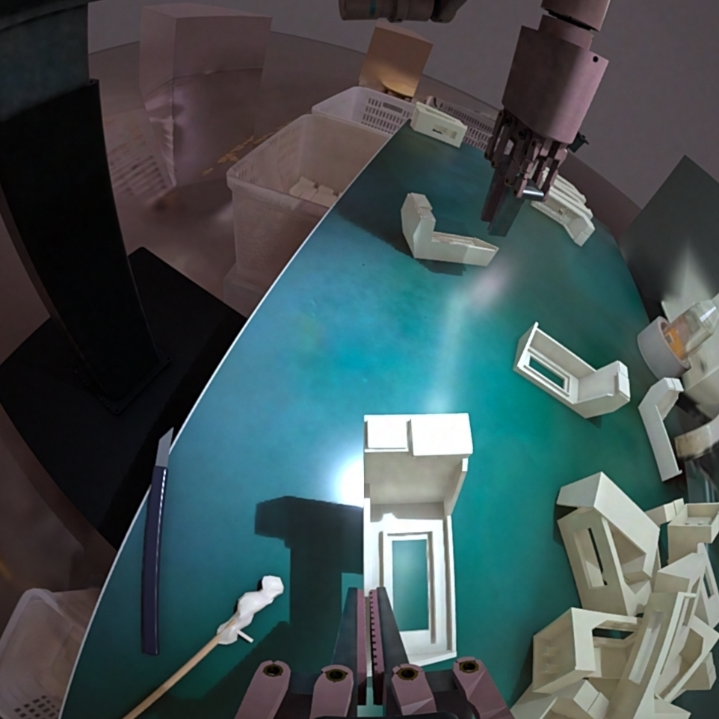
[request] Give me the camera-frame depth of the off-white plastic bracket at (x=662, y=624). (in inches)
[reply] Roughly 5.0 inches
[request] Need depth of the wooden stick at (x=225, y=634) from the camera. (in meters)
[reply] Roughly 0.150 meters
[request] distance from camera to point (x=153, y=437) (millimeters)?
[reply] Roughly 603 millimeters
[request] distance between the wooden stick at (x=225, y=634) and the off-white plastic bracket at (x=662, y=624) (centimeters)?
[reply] Roughly 28.1 centimeters
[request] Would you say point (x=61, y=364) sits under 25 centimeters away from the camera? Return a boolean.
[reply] False
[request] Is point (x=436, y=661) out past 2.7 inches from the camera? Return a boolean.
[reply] True
